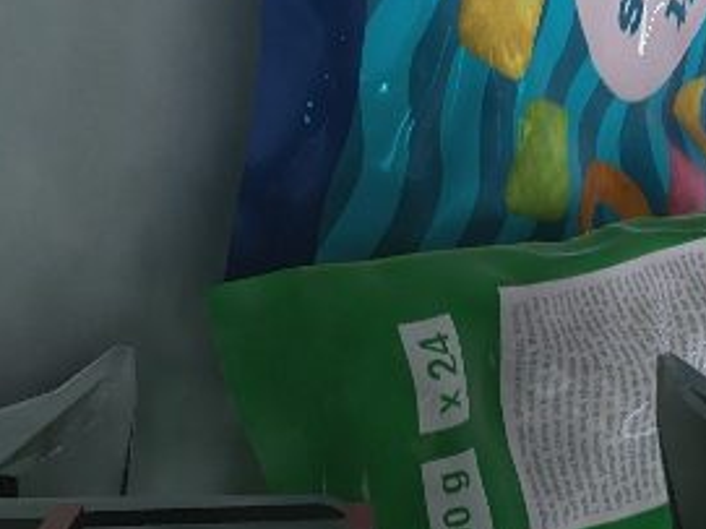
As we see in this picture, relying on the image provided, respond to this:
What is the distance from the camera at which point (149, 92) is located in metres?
0.202

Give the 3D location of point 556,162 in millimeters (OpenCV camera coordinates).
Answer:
(40, -20, 238)

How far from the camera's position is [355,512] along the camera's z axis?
4.57 inches

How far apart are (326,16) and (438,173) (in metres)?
0.035

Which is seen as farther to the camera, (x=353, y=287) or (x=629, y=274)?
(x=629, y=274)

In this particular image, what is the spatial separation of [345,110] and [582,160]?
0.070 m

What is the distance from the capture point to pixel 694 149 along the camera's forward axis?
0.938 feet

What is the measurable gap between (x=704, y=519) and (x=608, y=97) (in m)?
0.106

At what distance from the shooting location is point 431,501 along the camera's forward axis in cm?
19.6

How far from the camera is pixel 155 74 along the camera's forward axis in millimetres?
203

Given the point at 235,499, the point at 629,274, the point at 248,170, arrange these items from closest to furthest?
the point at 235,499 < the point at 248,170 < the point at 629,274

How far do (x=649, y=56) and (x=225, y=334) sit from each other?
0.133 m

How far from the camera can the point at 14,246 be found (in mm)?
183

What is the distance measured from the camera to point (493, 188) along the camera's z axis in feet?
0.732

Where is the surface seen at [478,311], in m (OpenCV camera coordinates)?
(0.021, 0.008, 0.201)

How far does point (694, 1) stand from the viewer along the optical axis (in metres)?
0.278

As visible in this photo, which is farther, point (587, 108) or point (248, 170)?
point (587, 108)

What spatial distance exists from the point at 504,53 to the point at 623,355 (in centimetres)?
5.8

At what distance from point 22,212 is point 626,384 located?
0.107 meters

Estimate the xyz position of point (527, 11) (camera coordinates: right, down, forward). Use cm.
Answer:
(3.2, -4.7, 22.1)

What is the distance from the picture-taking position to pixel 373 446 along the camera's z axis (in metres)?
0.190

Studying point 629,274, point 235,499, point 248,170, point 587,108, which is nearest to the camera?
point 235,499

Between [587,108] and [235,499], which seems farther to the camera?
[587,108]
